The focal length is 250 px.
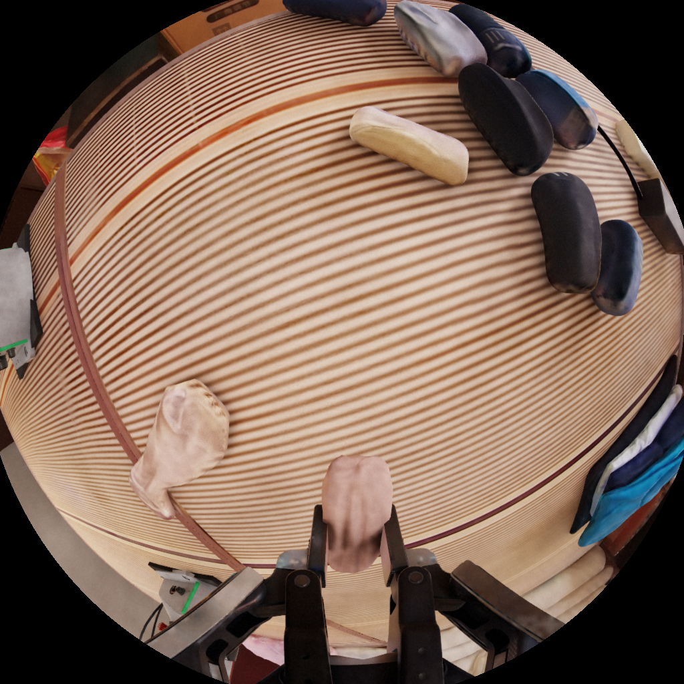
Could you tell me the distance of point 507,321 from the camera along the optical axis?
14.2 centimetres

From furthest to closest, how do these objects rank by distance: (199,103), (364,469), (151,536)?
1. (151,536)
2. (199,103)
3. (364,469)

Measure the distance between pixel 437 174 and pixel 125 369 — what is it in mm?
265

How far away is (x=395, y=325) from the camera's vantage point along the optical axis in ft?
0.469

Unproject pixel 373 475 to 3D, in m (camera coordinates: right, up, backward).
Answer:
(0.011, -0.048, -0.080)

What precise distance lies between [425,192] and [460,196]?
2.4cm

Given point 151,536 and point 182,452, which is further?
point 151,536

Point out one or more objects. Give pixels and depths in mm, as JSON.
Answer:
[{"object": "charcoal rolled socks", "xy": [558, 226], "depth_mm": 103}, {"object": "pale pink loose sock", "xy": [176, 440], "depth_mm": 149}, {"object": "black rolled socks", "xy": [500, 110], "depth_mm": 79}, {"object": "black folded garment", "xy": [590, 473], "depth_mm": 179}]

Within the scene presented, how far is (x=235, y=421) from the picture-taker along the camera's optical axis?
0.519 ft

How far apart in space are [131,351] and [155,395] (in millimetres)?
40

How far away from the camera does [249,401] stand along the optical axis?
15.4cm

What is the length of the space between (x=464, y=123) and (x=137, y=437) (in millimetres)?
374

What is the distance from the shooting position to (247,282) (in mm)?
137

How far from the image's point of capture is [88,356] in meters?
0.146

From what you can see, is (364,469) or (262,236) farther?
(262,236)

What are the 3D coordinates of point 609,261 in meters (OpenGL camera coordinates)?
(0.208, 0.063, -0.104)

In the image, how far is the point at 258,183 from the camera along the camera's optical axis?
123mm

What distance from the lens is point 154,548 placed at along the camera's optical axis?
22.6 cm
